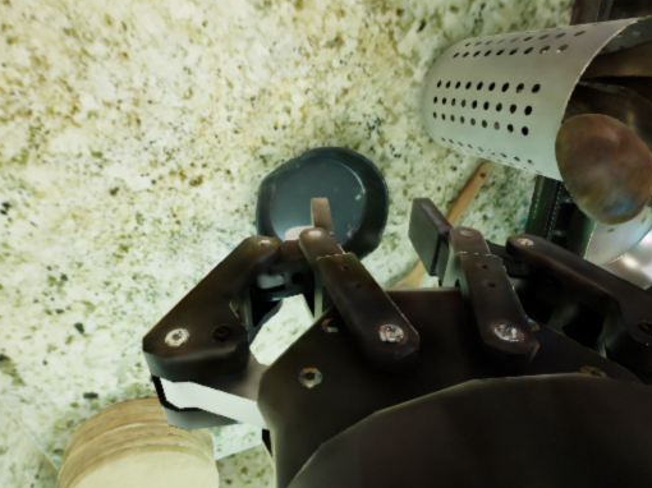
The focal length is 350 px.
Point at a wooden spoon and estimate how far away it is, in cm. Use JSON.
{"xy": [605, 194], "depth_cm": 21.4}
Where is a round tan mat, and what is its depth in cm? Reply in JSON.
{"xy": [143, 440], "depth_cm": 40.9}
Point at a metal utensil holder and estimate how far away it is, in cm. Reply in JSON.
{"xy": [561, 77], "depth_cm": 24.6}
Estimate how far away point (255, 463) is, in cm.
55.0
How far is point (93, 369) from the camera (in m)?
0.427
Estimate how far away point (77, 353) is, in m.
0.411
